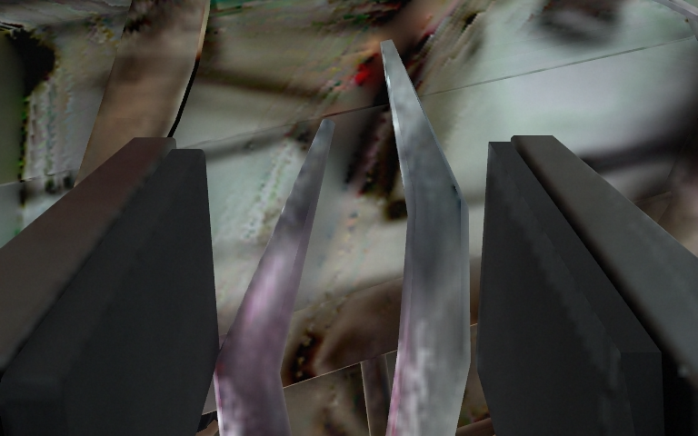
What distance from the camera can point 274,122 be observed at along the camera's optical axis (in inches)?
5.50

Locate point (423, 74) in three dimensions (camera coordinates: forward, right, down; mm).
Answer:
(143, 14, -26)

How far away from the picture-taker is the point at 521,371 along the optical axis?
6.0 centimetres

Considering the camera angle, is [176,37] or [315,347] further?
[315,347]

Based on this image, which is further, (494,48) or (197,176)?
(494,48)

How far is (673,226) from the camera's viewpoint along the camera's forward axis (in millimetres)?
128

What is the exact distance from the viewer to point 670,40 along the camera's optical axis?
0.146m

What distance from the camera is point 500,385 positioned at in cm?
6.8

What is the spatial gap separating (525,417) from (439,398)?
23mm

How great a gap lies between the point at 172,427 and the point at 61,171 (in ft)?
0.289

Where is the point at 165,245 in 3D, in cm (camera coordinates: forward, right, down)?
(5.9, -1.4, 0.2)

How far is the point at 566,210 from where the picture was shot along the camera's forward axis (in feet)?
0.186

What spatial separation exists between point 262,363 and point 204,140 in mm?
68

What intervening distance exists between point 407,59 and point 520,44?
0.070ft

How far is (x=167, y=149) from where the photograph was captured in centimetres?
7.3

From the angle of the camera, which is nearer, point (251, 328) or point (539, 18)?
point (251, 328)

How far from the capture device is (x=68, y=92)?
14.1 cm
